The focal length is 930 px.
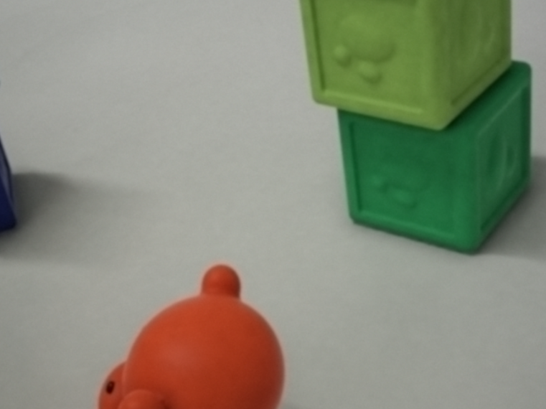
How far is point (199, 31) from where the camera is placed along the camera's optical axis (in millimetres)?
564

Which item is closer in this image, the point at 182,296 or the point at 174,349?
the point at 174,349

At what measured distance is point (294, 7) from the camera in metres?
0.57

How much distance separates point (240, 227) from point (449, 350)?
111 mm

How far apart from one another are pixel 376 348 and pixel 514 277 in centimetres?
5.9

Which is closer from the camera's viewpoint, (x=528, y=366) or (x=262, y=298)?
(x=528, y=366)

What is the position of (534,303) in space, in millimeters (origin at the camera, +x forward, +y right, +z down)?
(318, 89, 34)

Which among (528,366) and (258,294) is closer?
(528,366)

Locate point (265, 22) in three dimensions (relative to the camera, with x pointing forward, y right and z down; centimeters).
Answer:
(56.0, -0.4, -11.0)

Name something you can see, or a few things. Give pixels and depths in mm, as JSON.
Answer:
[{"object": "light green block", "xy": [374, 16], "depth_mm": 305}]

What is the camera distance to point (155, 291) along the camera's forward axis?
1.157 feet

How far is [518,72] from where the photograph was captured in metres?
0.34

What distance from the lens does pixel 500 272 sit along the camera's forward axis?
0.33 metres

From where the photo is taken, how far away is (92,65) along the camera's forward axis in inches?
21.42

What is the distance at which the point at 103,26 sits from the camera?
59.5 centimetres

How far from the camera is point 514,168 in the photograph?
1.183 feet

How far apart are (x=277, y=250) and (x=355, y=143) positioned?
5.3 cm

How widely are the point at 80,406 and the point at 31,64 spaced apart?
0.31m
